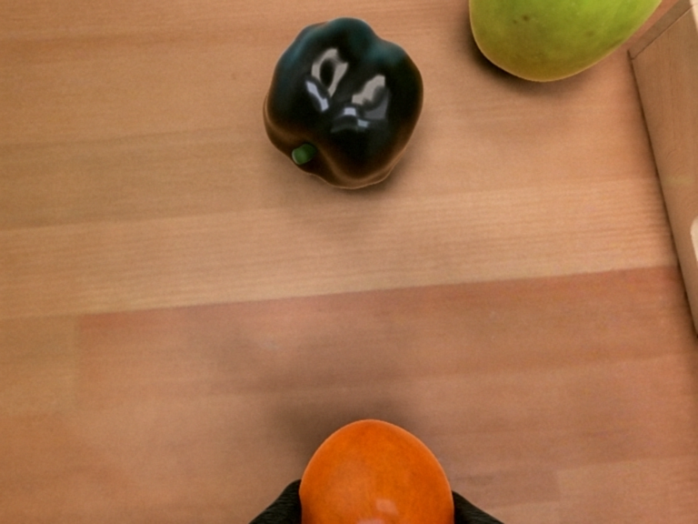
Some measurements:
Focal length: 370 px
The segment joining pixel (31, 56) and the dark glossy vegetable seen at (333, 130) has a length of 185 millimetres.
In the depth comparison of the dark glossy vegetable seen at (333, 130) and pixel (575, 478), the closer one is the dark glossy vegetable seen at (333, 130).
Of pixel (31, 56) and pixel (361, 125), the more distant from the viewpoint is pixel (31, 56).
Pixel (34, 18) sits 200 millimetres from the camera.
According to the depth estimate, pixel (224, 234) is 185 millimetres from the camera.
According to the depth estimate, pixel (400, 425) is 173 millimetres from the camera.
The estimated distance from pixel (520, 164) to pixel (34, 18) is 270 millimetres.
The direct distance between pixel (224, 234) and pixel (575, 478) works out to 201 millimetres.
